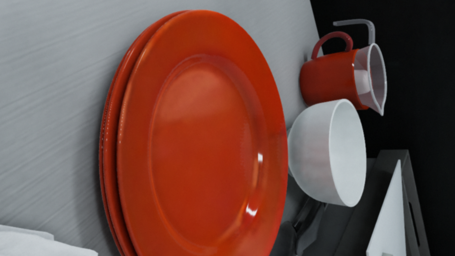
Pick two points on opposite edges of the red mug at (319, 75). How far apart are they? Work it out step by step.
Actual size: about 7.5 cm
Opposite edges: (299, 79), (353, 70)
Size in pixels = sqrt((353 - 299)^2 + (79 - 70)^2) = 55 px
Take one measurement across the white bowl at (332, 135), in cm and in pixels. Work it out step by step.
Actual size: about 11.9 cm
Opposite edges: (324, 102), (328, 203)
Size in pixels = sqrt((328 - 324)^2 + (203 - 102)^2) = 101 px
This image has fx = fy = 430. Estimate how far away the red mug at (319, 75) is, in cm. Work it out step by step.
Distance from the camera = focal length * actual size / size in pixels = 430 * 7.5 / 55 = 58.6 cm
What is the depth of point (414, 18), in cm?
65.1
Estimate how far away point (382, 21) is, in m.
0.679
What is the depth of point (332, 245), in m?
0.554
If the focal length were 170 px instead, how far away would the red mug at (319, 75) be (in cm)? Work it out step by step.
Distance from the camera = focal length * actual size / size in pixels = 170 * 7.5 / 55 = 23.2 cm
